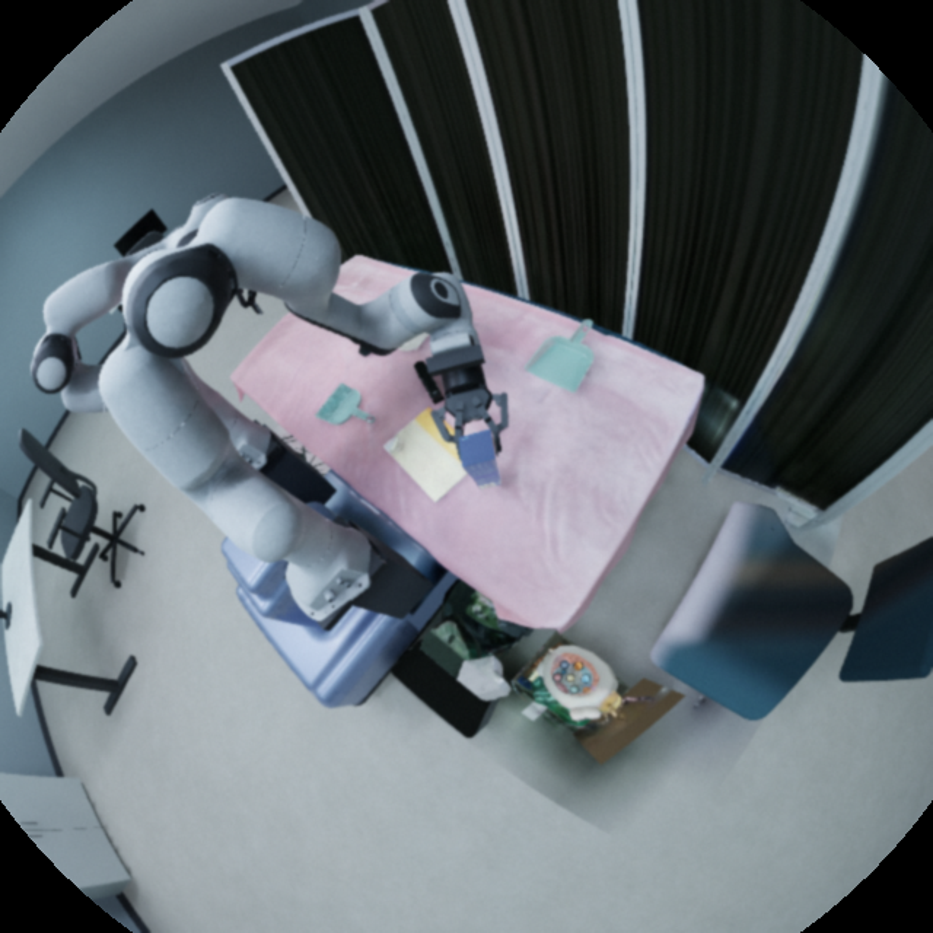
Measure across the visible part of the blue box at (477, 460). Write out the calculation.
True size ≈ 5.7 cm
Endpoints: (462, 464), (498, 456)
Size in pixels = √((498 - 462)² + (464 - 456)²) = 37 px
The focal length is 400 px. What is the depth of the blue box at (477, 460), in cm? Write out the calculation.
Depth = focal length · true size / size in pixels = 400 · 5.7 / 37 = 61.6 cm
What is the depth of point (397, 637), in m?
1.146
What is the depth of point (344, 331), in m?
0.589
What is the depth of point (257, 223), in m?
0.322
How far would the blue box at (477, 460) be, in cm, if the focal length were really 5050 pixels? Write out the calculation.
Depth = focal length · true size / size in pixels = 5050 · 5.7 / 37 = 778.0 cm
